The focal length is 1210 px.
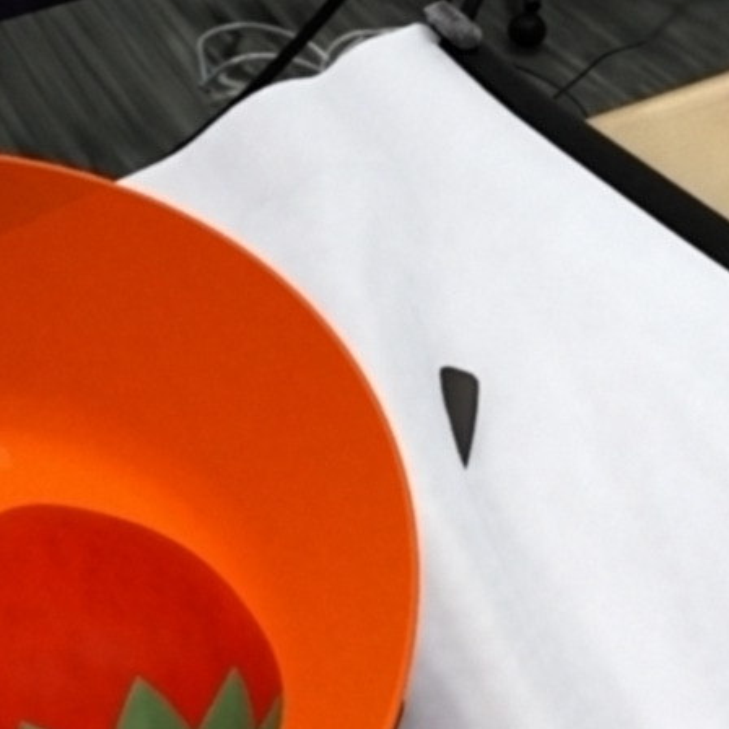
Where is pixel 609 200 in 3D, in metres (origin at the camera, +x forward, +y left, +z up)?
(0.244, -0.050, 0.033)

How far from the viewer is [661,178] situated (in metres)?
0.249

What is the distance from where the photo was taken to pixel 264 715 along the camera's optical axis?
0.134 meters

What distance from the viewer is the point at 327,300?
207 mm

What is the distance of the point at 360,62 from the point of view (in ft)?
0.841

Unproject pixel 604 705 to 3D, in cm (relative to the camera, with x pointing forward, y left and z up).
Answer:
(17.5, -3.5, -5.0)

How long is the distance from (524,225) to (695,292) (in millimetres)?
35

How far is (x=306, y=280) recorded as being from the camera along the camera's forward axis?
213mm

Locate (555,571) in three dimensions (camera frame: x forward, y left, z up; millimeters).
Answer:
(191, -30, -33)

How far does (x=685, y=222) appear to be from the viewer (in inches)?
9.40

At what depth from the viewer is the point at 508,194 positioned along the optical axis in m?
0.241

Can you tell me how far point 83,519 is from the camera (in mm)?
141

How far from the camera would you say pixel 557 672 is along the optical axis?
172mm

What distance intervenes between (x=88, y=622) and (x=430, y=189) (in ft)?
0.453
